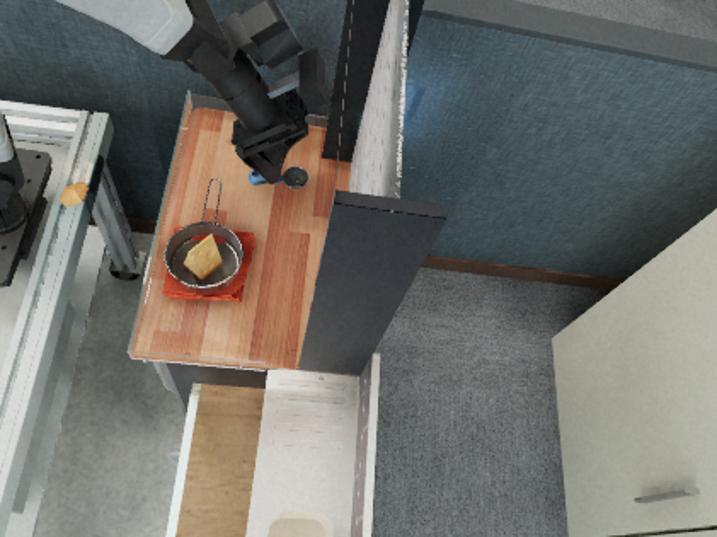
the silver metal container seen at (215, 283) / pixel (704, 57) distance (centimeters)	78.9
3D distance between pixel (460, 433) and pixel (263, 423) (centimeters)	71.7
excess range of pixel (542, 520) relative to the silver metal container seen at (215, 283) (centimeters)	51.6
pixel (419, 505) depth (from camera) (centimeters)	131.3
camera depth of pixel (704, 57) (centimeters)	89.7
